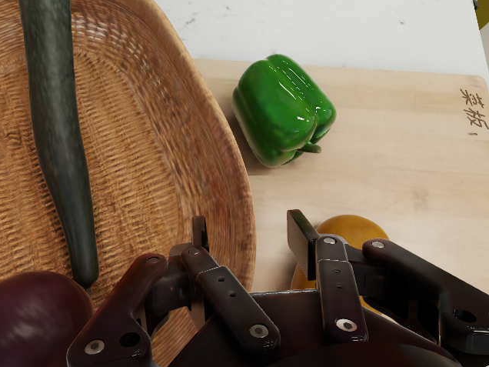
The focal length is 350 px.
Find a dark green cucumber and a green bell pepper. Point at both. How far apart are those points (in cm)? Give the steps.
Dark green cucumber: pixel (53, 45), depth ≈ 27.1 cm
Green bell pepper: pixel (292, 122), depth ≈ 26.2 cm
Difference in the image plane ≈ 19.2 cm
Depth difference = 27.1 − 26.2 = 0.9 cm
Straight-line distance = √(difference in the image plane² + depth difference²) = √(19.2² + 0.9²) = 19.2 cm
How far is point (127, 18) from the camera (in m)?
0.330
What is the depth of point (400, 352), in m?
0.068
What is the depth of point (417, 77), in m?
0.353
